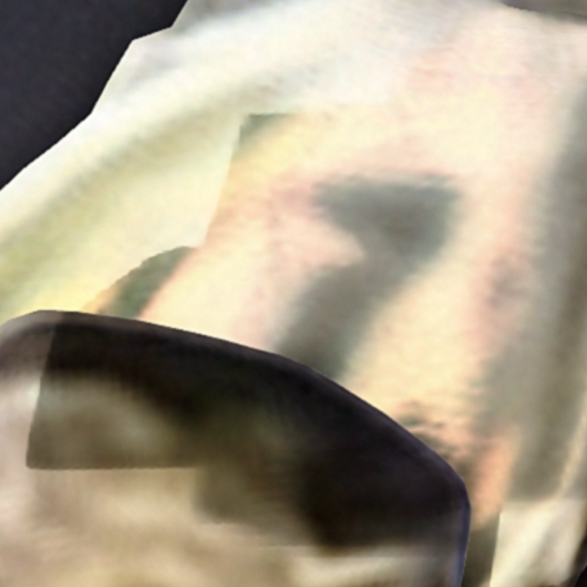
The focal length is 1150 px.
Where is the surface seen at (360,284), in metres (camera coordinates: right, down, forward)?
(0.006, -0.001, 0.111)

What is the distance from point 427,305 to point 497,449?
0.015 meters

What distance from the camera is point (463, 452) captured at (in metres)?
0.105

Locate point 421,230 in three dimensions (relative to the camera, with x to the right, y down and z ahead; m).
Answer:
(0.012, -0.006, 0.111)

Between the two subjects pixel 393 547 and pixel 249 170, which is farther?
pixel 249 170

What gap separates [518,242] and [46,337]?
44 mm

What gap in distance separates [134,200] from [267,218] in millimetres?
14

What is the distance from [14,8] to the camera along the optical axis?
0.135 meters

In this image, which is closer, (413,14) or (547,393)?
(547,393)

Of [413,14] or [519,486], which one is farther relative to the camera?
[413,14]

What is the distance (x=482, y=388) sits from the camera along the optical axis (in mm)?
106

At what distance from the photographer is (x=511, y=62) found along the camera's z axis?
119 millimetres

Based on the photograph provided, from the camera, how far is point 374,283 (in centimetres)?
11.1

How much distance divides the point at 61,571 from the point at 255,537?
18 millimetres

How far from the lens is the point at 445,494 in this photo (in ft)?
0.323

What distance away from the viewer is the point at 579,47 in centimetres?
12.1

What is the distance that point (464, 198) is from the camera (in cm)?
11.0
